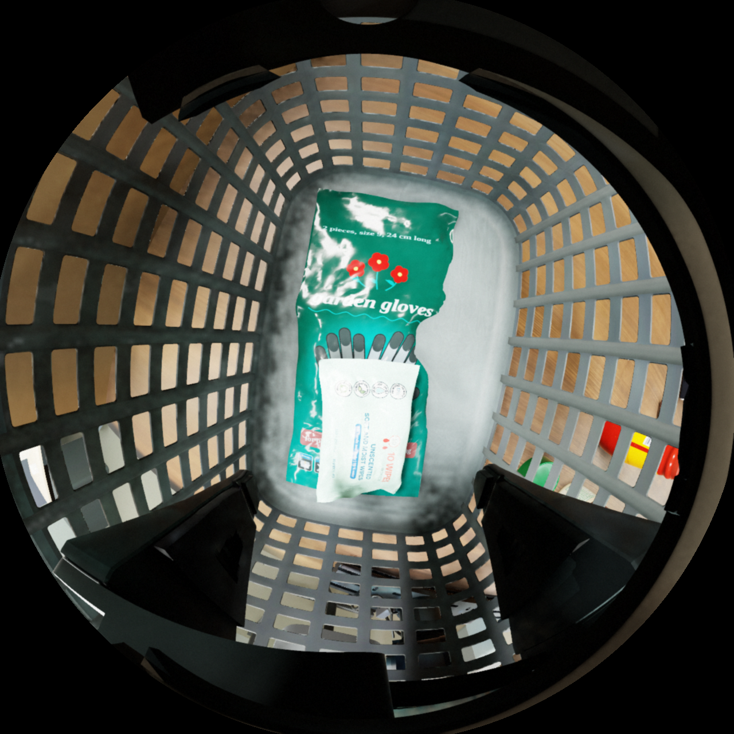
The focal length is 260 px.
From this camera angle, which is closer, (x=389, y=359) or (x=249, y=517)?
(x=249, y=517)

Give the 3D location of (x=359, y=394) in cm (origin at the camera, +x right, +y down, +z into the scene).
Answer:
(-0.6, 2.1, 20.2)

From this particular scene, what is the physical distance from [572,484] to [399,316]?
0.19 meters

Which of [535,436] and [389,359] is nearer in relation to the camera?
[535,436]

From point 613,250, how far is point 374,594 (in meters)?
0.43

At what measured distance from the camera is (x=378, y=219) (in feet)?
0.69

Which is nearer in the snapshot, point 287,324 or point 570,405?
point 570,405

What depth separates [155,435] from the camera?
110 mm

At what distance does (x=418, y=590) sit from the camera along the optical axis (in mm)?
268

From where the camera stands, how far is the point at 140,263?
82 millimetres

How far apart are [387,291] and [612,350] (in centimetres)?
18.1

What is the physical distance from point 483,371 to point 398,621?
0.773 feet

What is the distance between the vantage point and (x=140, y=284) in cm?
25.5

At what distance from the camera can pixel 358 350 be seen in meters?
0.23

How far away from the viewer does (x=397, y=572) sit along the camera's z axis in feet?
0.96

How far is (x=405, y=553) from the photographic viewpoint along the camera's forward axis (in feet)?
0.68

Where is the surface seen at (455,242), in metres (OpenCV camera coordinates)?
(0.086, -0.121, 0.223)
